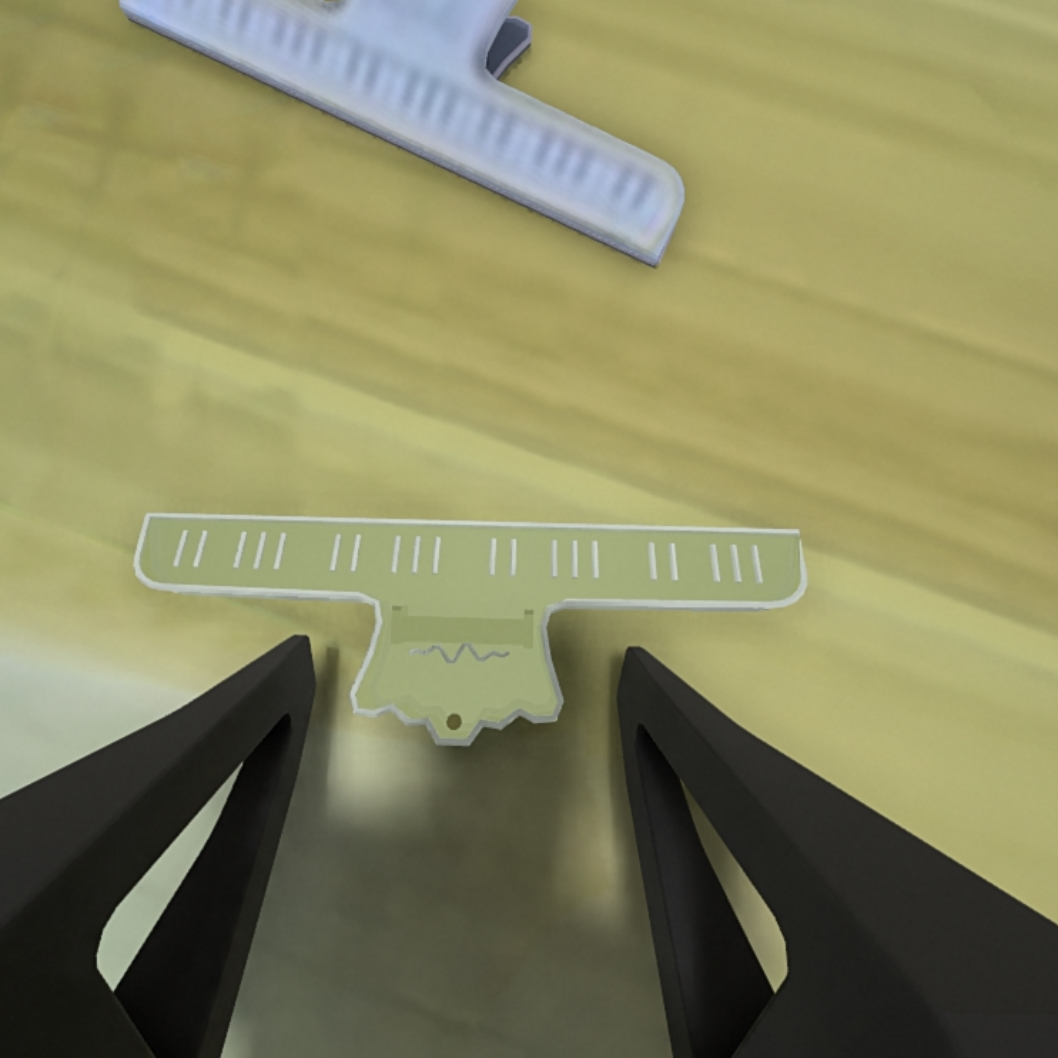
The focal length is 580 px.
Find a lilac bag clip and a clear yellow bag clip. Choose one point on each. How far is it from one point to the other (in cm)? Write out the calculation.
Lilac bag clip: at (455, 50), depth ≈ 13.0 cm
Clear yellow bag clip: at (481, 586), depth ≈ 12.2 cm
Gap across the image ≈ 12.0 cm
Depth gap = 13.0 − 12.2 = 0.8 cm
Total distance = √(gap across the image² + depth gap²) = √(12.0² + 0.8²) = 12.0 cm
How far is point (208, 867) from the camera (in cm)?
8.8
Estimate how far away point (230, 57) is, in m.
0.139
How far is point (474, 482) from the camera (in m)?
0.133
